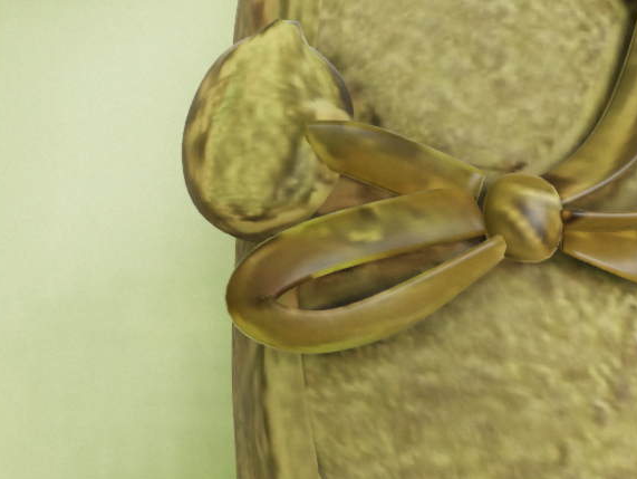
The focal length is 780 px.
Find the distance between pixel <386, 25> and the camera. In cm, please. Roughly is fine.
10 cm.
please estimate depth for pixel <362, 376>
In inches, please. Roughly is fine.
3 in.
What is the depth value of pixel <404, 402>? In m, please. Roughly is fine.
0.08 m.
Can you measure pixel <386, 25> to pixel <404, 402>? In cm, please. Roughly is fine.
5 cm.
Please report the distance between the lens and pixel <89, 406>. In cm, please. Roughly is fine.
22 cm.
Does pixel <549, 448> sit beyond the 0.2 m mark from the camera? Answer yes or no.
No.
